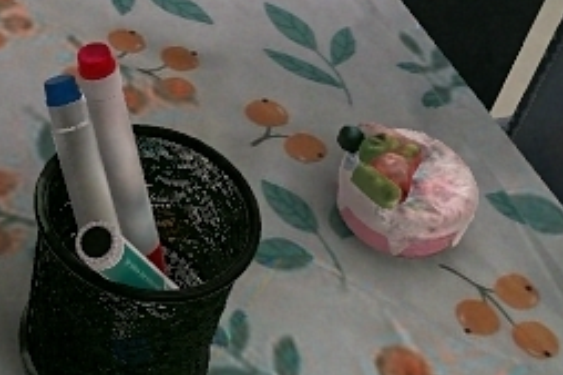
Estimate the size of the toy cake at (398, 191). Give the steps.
True span ≈ 6.7 cm
Edge pixels: (339, 180), (476, 207)
Span in the image = √((476 − 339)² + (207 − 180)²) = 140 px
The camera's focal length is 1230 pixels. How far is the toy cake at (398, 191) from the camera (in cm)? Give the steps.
Distance from the camera = focal length × true span ÷ span in the image = 1230 × 6.7 ÷ 140 = 58.9 cm
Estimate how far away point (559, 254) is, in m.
0.628
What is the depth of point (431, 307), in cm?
59.0
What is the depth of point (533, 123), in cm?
83.2
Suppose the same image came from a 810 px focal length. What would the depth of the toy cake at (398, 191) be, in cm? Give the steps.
Distance from the camera = focal length × true span ÷ span in the image = 810 × 6.7 ÷ 140 = 38.8 cm
